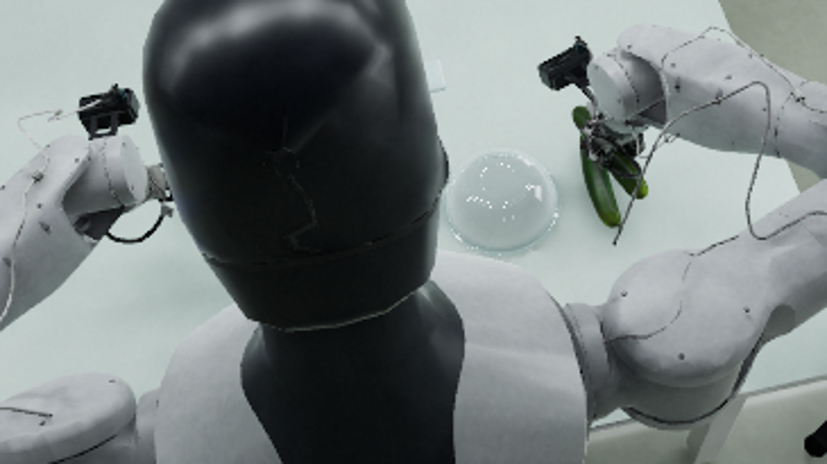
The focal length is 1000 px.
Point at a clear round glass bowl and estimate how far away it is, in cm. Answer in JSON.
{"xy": [513, 191], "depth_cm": 136.6}
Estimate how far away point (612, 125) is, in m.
1.185
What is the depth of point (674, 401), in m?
0.779
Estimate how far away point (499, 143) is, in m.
1.485
